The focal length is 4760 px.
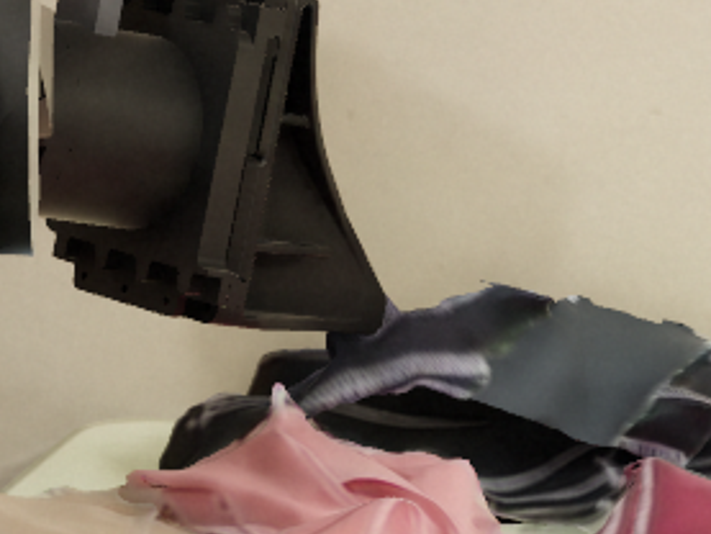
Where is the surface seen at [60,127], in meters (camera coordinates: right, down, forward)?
(-0.083, -0.039, 1.337)

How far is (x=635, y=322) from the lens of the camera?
1481 mm

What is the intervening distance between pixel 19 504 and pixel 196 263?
98mm

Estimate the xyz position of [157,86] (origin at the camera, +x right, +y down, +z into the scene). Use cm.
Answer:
(-5.7, -5.2, 136.2)

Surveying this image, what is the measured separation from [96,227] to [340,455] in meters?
0.099

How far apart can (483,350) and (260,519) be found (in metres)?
0.116

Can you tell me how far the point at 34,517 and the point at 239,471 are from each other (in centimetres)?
6.1

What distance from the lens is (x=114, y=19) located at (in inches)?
53.76

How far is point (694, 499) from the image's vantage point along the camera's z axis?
136.6 centimetres

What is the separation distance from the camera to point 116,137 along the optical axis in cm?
135.0

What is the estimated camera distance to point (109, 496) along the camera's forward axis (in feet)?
4.645

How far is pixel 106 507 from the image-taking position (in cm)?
140.8

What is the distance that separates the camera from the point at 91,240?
140.4 centimetres

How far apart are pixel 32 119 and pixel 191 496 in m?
0.398

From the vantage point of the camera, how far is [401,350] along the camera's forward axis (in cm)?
144.3

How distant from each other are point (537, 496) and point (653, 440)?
0.142 ft

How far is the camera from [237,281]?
1369 millimetres

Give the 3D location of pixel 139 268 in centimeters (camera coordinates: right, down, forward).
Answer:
(-6.3, 0.0, 138.5)
